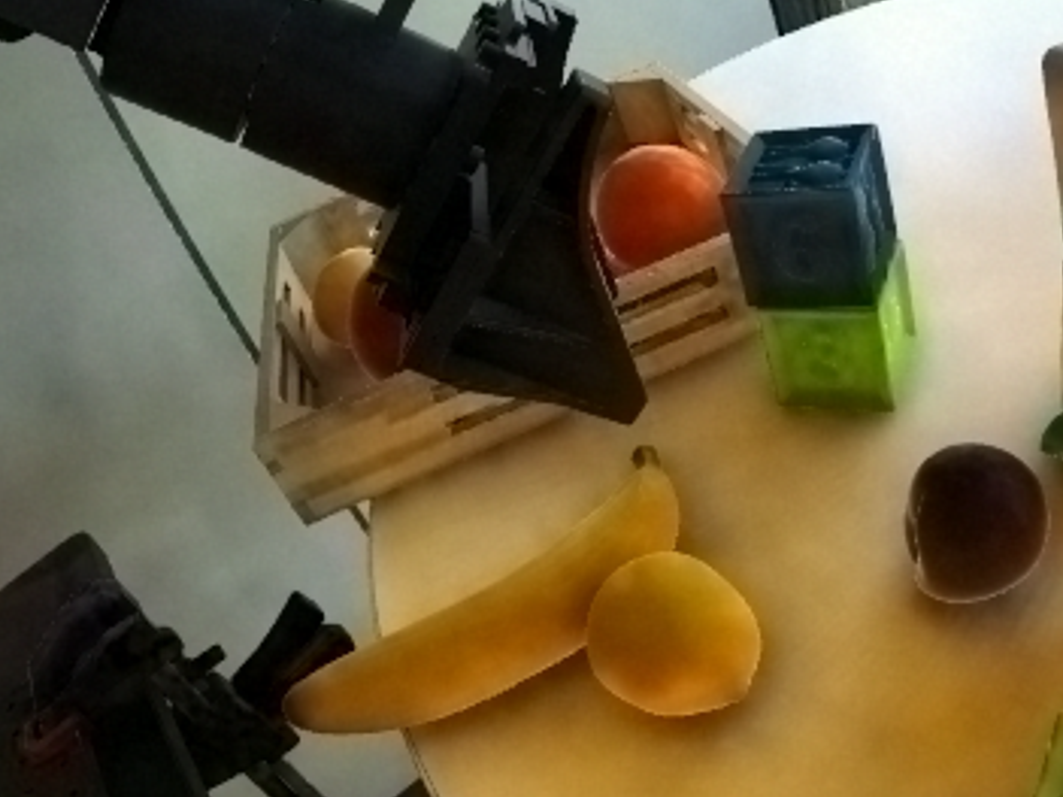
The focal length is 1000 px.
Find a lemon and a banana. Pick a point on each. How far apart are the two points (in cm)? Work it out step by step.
Lemon: pixel (701, 628), depth ≈ 30.3 cm
Banana: pixel (452, 662), depth ≈ 34.8 cm
Offset in the image plane ≈ 8.5 cm
Depth offset = 34.8 - 30.3 = 4.5 cm
Distance = sqrt(offset in the image plane^2 + depth offset^2) = sqrt(8.5^2 + 4.5^2) = 9.6 cm
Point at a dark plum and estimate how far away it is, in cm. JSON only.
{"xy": [997, 501], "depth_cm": 29.7}
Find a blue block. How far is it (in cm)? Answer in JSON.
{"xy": [813, 198], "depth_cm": 36.3}
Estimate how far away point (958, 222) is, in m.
0.505
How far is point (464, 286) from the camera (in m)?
0.280
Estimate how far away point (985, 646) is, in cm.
31.2
